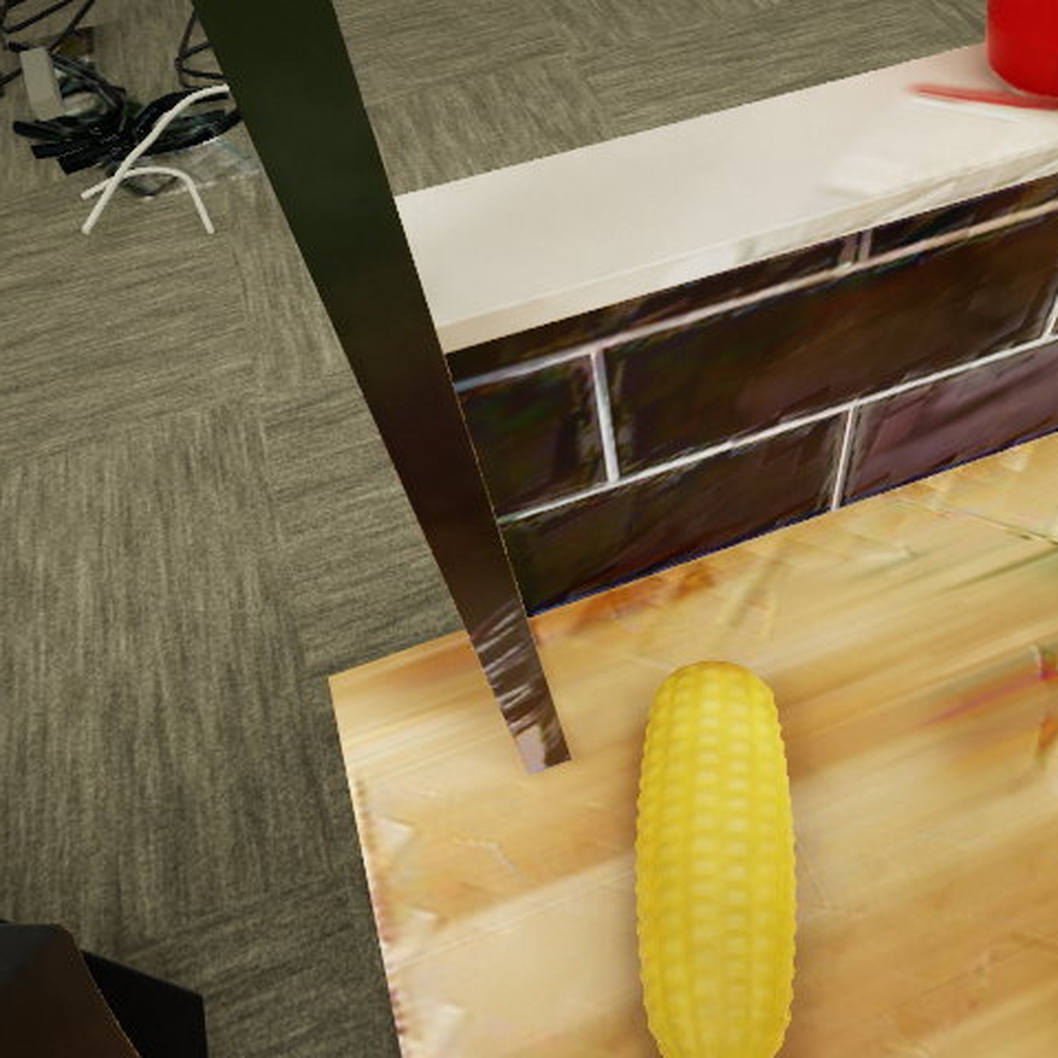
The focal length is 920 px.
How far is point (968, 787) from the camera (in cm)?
23.1
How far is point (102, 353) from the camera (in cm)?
117.7
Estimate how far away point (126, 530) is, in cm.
100.7
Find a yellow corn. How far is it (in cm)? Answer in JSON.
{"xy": [735, 933], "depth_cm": 18.6}
